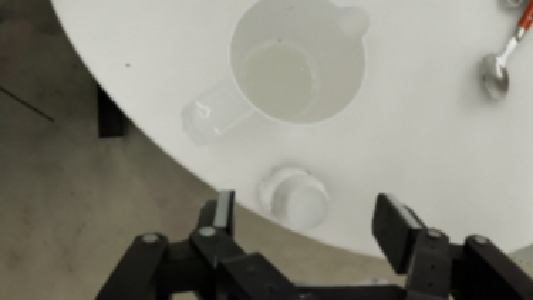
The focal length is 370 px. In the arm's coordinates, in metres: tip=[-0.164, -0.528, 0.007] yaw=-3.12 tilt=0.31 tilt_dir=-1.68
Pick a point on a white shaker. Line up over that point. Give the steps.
White shaker: pixel (297, 195)
Spot straight below the gripper: (286, 190)
Gap right in the picture ≈ 0.006 m
Gap up in the picture ≈ -0.002 m
Picture right, in the arm's axes = (cos(yaw), sin(yaw)) = (cos(-3.12), sin(-3.12)) = (-1.000, -0.022)
Picture up, in the arm's axes = (-sin(yaw), cos(yaw)) = (0.022, -1.000)
Move = gap right × picture right + gap up × picture up = 0.006 × (-1.000, -0.022) + (-0.002) × (0.022, -1.000) = (-0.006, 0.002) m
Target = tip + move = (-0.164, -0.528) + (-0.006, 0.002) = (-0.170, -0.526) m
Length of the move = √((-0.006)² + 0.002²) = 0.006 m
Lined up before moving (within 0.02 m)? 0.006 < 0.02, so yes
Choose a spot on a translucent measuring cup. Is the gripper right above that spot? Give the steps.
Translucent measuring cup: pixel (282, 61)
Spot straight below the gripper: (286, 190)
Gap right in the picture ≈ 0.003 m
Gap up in the picture ≈ 0.095 m
Picture right, in the arm's axes = (cos(yaw), sin(yaw)) = (cos(-3.12), sin(-3.12)) = (-1.000, -0.022)
Picture up, in the arm's axes = (-sin(yaw), cos(yaw)) = (0.022, -1.000)
Move = gap right × picture right + gap up × picture up = 0.003 × (-1.000, -0.022) + 0.095 × (0.022, -1.000) = (-0.001, -0.095) m
Target = tip + move = (-0.164, -0.528) + (-0.001, -0.095) = (-0.165, -0.623) m
Length of the move = √((-0.001)² + (-0.095)²) = 0.095 m
Lined up (within 0.02 m)? 0.095 ≥ 0.02, so no
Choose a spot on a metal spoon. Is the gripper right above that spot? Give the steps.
Metal spoon: pixel (498, 68)
Spot straight below the gripper: (286, 190)
Gap right in the picture ≈ 0.222 m
Gap up in the picture ≈ 0.116 m
Picture right, in the arm's axes = (cos(yaw), sin(yaw)) = (cos(-3.12), sin(-3.12)) = (-1.000, -0.022)
Picture up, in the arm's axes = (-sin(yaw), cos(yaw)) = (0.022, -1.000)
Move = gap right × picture right + gap up × picture up = 0.222 × (-1.000, -0.022) + 0.116 × (0.022, -1.000) = (-0.219, -0.121) m
Target = tip + move = (-0.164, -0.528) + (-0.219, -0.121) = (-0.383, -0.649) m
Length of the move = √((-0.219)² + (-0.121)²) = 0.250 m
Lined up (within 0.02 m)? 0.250 ≥ 0.02, so no
